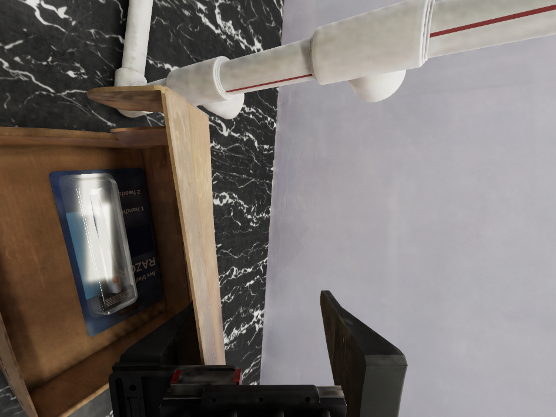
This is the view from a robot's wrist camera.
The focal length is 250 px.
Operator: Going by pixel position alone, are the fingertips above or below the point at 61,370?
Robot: above
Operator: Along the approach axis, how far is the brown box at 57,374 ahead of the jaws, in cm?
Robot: 6.2cm
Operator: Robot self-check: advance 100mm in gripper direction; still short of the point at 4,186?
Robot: no
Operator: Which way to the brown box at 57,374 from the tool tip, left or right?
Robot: left
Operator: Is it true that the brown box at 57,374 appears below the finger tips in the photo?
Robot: yes
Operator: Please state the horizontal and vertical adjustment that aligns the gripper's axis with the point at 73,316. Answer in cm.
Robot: 22.4cm to the left, then 5.6cm down
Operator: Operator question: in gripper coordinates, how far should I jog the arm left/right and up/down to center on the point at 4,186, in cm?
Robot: 24.4cm to the left, then 9.4cm up
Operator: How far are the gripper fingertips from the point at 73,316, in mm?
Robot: 245mm
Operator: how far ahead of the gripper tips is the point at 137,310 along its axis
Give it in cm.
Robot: 14.2cm
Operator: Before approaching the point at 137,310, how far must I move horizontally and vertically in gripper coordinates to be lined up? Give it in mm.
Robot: 184mm to the left, then 83mm down
